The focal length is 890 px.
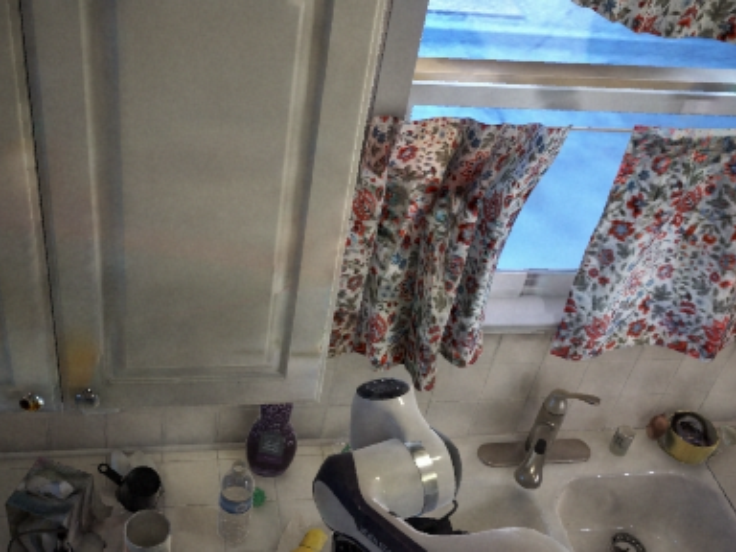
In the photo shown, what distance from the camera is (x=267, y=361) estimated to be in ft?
4.203

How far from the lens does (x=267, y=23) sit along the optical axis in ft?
3.099

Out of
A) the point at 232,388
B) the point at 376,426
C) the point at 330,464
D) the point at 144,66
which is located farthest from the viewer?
the point at 232,388

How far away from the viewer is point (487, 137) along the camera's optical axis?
56.30 inches

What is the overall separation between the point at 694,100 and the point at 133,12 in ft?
3.495

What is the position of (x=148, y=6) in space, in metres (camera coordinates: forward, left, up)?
(0.906, 0.225, 0.277)

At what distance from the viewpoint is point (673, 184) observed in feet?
5.184

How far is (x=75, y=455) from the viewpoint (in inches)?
70.35

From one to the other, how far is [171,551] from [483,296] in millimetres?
752

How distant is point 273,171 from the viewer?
3.502 ft

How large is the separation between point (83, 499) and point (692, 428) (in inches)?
53.08

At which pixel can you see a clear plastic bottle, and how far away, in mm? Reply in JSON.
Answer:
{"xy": [240, 499], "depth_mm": 1603}

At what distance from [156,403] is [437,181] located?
0.579 metres

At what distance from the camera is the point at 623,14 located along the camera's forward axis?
131.8 centimetres

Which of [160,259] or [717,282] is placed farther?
[717,282]

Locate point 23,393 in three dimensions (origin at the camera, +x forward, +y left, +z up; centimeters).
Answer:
(122.7, 48.2, -16.5)

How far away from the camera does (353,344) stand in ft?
5.515

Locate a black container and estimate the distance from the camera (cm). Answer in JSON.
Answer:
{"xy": [135, 497], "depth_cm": 166.6}

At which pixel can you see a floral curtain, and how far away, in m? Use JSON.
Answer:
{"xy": [725, 275], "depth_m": 1.693}

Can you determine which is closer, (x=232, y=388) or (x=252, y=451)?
(x=232, y=388)
